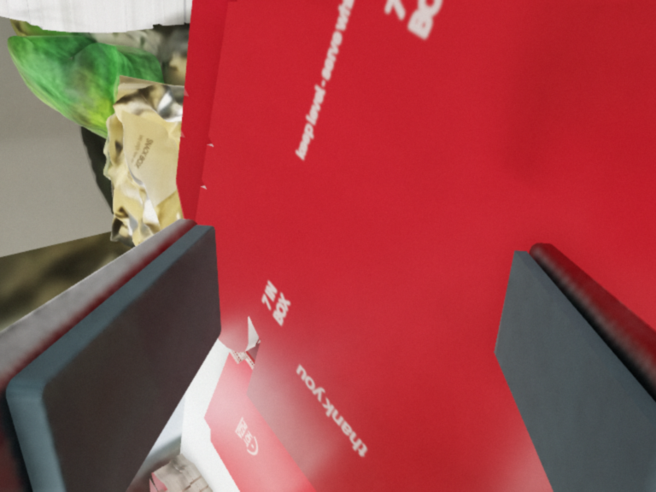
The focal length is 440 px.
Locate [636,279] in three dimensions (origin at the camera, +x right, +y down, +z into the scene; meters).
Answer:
(0.062, 0.007, 0.086)

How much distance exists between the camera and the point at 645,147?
0.079 m

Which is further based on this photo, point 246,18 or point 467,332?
point 246,18

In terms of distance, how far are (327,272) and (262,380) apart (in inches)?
3.34

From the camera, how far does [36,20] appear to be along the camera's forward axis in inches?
25.91

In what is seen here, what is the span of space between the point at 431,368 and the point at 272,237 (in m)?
0.079

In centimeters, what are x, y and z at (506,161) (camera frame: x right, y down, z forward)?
(4.1, -1.9, 9.9)

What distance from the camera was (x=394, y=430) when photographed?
15.2 centimetres

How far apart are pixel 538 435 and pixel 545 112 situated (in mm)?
64

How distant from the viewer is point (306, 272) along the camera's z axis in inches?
6.46

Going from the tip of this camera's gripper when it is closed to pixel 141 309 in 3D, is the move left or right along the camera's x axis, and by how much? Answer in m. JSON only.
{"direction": "left", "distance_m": 0.027}

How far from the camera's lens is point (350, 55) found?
0.402 feet

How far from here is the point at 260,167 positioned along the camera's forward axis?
167mm

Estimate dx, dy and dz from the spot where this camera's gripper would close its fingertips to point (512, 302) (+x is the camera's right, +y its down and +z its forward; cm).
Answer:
(2.5, 0.1, -0.7)

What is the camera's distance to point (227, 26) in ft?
0.519

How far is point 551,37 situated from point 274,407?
18.5 centimetres

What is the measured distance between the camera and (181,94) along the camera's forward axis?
646 mm

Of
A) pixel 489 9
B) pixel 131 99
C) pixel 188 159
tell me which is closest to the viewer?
pixel 489 9

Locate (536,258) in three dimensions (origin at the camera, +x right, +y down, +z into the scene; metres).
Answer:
(0.033, 0.002, 0.069)

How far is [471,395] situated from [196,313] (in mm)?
87

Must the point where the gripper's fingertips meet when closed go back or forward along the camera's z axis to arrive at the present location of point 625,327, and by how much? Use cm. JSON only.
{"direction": "back", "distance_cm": 3.1}

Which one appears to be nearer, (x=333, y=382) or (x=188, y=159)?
(x=333, y=382)

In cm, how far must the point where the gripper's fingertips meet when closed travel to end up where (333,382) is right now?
10.2

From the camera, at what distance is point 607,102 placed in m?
0.082

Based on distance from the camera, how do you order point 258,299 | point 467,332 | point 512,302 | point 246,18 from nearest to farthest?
point 512,302, point 467,332, point 246,18, point 258,299

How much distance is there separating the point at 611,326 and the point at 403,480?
0.131 meters

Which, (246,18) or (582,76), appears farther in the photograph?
(246,18)
